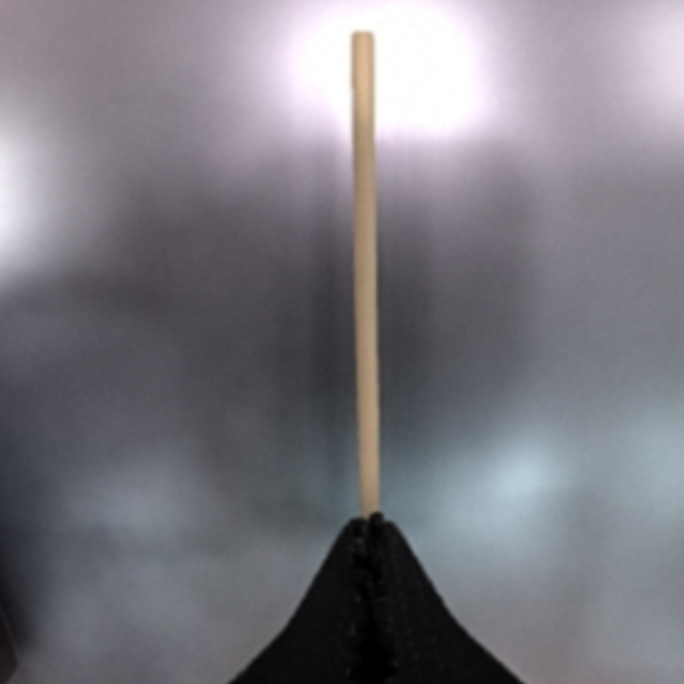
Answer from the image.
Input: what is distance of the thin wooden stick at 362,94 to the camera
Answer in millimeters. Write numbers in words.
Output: Seventy-three millimetres.
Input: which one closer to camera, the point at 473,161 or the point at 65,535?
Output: The point at 473,161.
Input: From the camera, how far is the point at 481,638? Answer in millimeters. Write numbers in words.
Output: One hundred nine millimetres.
